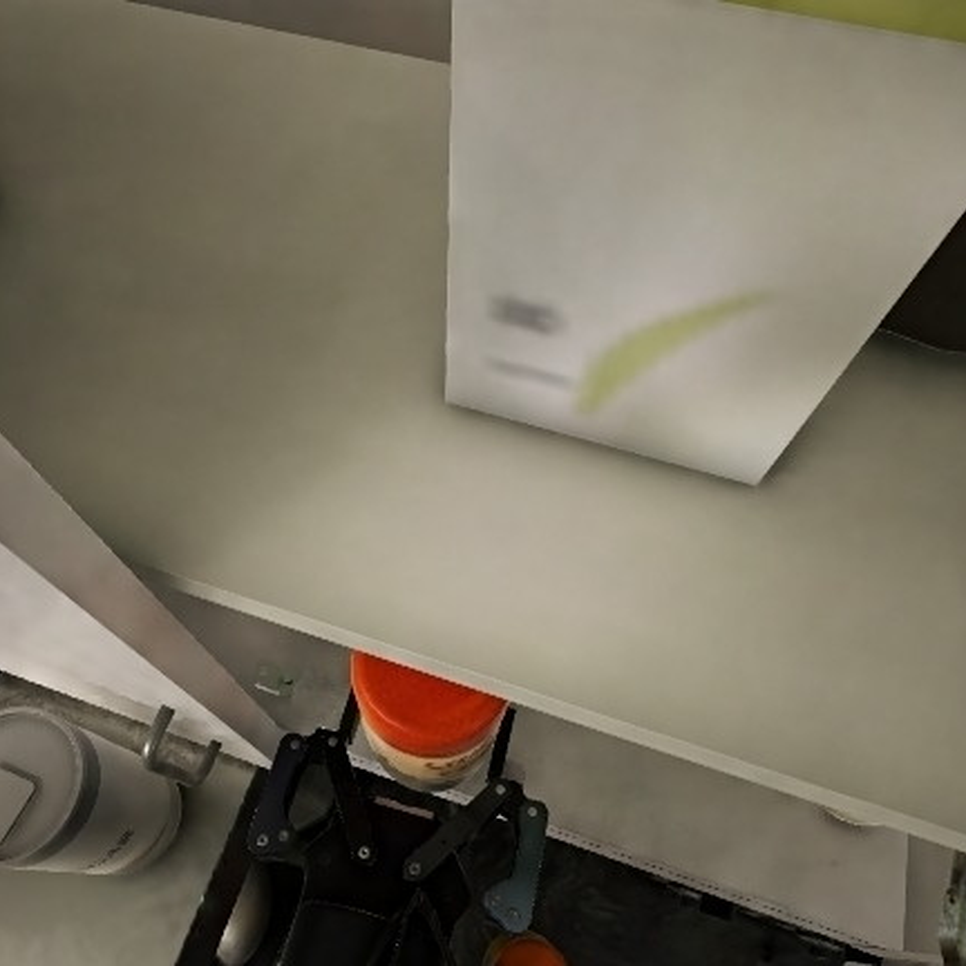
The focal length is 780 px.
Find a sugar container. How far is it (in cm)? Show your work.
Location: (92, 808)
Edges: (50, 872), (60, 717)
Span in the image = √((60 - 50)² + (872 - 717)²) = 155 px
Real span ≈ 8.7 cm
Depth = focal length × real span / span in the image = 780 × 8.7 / 155 = 43.8 cm
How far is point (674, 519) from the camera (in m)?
0.274
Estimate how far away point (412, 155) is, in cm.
36.5
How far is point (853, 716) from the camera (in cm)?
24.1
